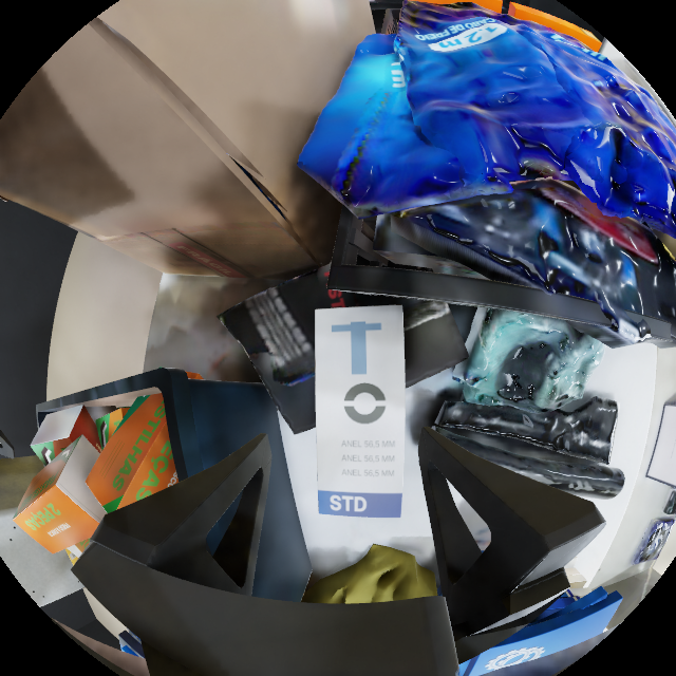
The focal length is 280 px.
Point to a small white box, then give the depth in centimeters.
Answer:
(358, 351), 15.0 centimeters

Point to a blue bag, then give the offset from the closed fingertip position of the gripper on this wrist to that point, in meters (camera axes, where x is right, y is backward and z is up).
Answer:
[609, 196], offset (0.123, 0.038, 0.109)

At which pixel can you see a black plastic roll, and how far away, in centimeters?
(578, 440), 15.7 centimeters

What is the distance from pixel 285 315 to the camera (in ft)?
0.597

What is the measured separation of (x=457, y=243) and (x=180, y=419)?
0.498ft

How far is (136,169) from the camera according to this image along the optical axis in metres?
0.078

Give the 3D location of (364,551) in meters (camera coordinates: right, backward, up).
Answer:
(0.024, -0.197, -0.193)

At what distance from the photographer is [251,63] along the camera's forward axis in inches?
2.50

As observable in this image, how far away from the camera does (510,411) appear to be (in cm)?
17.9

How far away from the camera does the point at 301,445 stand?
0.729 feet

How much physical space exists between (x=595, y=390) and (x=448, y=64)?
274mm

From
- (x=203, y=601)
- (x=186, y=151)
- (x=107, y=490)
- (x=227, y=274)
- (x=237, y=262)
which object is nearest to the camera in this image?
(x=203, y=601)

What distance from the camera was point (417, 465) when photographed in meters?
0.200

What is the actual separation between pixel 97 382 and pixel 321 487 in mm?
1909

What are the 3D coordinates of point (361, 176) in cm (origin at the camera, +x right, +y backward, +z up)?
(1.0, -10.0, 6.6)

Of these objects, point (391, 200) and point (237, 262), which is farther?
point (237, 262)

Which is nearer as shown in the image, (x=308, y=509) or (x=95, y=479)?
(x=95, y=479)

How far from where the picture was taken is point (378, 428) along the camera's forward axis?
0.471 ft

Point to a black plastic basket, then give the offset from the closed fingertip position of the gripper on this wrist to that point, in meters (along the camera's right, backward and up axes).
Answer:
(371,278), offset (0.012, -0.006, 0.069)

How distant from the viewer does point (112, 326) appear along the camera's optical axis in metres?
1.295

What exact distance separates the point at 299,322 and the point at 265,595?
19.2 cm
